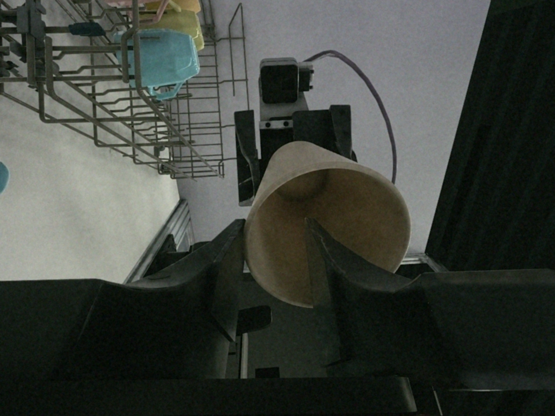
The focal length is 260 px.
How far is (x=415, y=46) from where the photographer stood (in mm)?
779

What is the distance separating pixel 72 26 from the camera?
0.708 ft

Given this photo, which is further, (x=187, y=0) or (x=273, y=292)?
(x=187, y=0)

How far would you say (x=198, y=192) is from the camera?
0.91 m

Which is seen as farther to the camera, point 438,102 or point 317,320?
point 438,102

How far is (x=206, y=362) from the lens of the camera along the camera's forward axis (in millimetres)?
84

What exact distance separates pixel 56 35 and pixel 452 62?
980 mm

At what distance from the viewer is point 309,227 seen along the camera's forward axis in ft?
0.41

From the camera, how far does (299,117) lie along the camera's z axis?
283 mm

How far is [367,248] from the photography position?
0.17 meters

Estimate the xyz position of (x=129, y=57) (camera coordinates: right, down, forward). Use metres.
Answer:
(-0.227, -0.231, 0.399)

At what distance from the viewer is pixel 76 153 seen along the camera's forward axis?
37.1 cm

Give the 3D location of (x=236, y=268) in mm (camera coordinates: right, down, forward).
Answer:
(-19, 27, 117)

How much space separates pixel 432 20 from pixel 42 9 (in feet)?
3.03

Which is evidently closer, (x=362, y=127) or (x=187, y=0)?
(x=187, y=0)

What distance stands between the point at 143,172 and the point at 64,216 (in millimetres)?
260

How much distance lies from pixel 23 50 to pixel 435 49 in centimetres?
96.1
